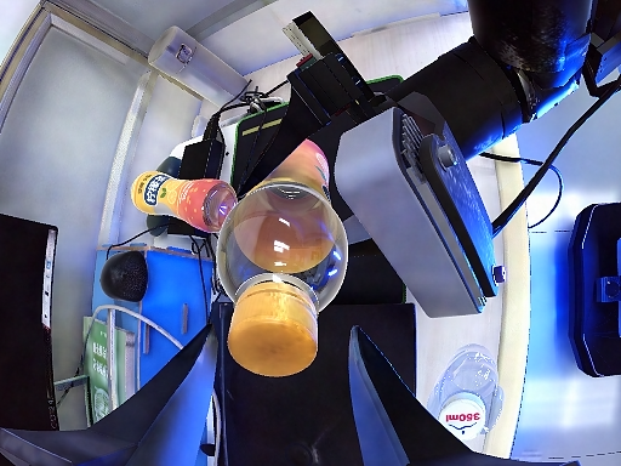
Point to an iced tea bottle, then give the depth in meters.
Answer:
(205, 215), 0.368 meters

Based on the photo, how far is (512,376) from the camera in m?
0.280

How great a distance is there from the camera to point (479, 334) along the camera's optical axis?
316 millimetres

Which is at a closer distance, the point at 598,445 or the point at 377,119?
the point at 377,119

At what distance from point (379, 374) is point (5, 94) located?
0.601m

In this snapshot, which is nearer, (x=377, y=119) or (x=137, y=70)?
(x=377, y=119)

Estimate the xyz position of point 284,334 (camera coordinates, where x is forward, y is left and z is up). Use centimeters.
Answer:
(9.6, 0.8, -3.2)

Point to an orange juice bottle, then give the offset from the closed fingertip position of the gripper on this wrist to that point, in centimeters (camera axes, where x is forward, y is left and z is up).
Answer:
(312, 245), offset (1.7, -1.0, 3.0)

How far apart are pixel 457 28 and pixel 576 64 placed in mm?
397

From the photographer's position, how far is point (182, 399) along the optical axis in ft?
0.242

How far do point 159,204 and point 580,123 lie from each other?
466 mm

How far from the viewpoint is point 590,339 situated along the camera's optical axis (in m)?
0.623

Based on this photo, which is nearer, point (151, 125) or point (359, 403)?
point (359, 403)

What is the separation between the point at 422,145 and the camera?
0.074 m

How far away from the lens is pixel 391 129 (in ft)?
0.245

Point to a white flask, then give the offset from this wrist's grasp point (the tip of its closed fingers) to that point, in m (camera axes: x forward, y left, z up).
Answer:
(186, 66), offset (0.374, 0.212, 0.331)

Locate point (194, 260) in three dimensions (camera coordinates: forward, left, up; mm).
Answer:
(423, 162, -38)

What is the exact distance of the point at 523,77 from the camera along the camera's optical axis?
114mm

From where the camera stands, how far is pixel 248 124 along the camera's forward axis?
0.474 m

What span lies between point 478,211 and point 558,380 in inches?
44.17
